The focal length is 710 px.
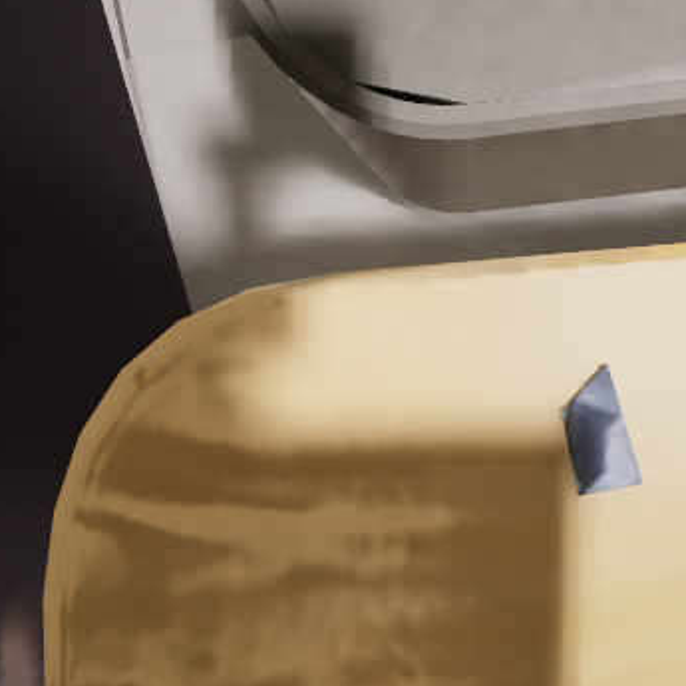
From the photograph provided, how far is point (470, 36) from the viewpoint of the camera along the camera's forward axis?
0.508ft

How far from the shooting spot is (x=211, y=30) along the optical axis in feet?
1.33

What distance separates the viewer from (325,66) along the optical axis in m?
0.16

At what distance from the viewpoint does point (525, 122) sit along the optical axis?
0.506 ft

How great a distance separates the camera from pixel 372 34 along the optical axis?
15.9cm

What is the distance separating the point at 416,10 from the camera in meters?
0.16

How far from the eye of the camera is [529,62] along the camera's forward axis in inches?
6.02
